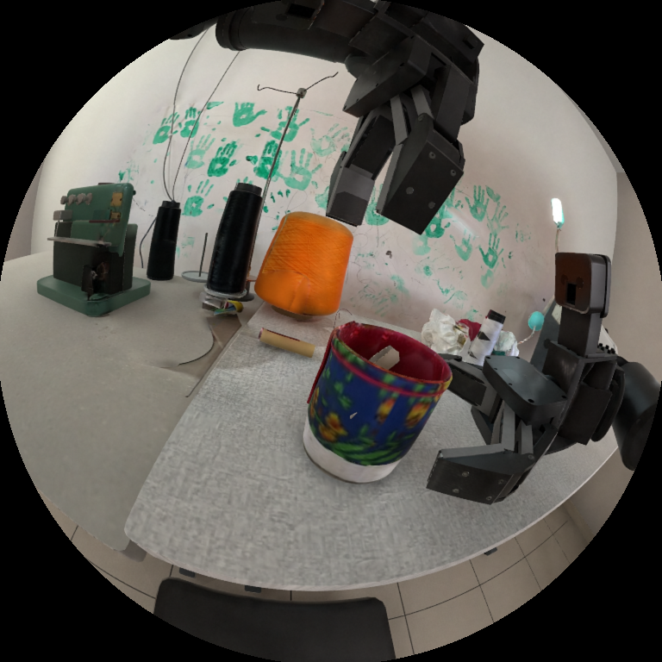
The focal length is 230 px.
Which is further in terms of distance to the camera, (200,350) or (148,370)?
(200,350)

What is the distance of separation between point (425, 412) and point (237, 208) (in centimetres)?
36.1

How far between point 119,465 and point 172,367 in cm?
12.9

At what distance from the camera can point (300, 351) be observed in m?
0.28

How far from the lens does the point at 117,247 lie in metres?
0.22

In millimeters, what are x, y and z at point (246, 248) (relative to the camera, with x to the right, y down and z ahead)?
(-137, -134, 342)

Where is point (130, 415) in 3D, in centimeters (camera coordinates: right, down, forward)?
(-16.2, 6.8, 12.7)

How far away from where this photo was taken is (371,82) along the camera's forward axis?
0.262 ft

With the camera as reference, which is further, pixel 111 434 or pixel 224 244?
pixel 224 244

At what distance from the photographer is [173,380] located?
18.6cm

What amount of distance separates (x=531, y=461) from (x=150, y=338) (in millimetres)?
371

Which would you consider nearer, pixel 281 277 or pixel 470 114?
pixel 470 114

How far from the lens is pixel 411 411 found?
110 millimetres

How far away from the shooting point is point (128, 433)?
0.370 feet

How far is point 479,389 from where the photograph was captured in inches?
6.19

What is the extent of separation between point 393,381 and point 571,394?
158 millimetres

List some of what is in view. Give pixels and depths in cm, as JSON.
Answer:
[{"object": "green sewing machine", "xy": [97, 252], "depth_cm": 20.9}, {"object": "tall black thread cone", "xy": [239, 206], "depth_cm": 30.3}, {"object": "large orange yarn cone", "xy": [313, 271], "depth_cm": 35.2}, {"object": "blue floral cup", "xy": [370, 442], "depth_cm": 11.6}, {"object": "thread stand", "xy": [249, 278], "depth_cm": 46.2}]

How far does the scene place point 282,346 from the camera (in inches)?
10.91
